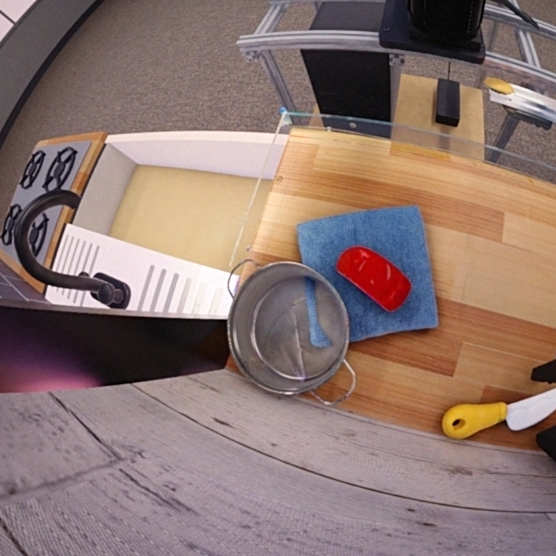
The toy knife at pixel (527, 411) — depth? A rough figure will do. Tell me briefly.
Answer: That's 17 cm.
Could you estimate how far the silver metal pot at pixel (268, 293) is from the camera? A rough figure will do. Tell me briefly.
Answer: Approximately 26 cm.
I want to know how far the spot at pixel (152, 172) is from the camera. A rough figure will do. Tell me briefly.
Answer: Its depth is about 47 cm.
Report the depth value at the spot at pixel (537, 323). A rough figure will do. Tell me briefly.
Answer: 19 cm from the camera.
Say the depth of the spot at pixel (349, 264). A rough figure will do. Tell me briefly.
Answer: That's 22 cm.
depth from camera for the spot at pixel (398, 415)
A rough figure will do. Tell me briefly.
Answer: Maybe 21 cm.
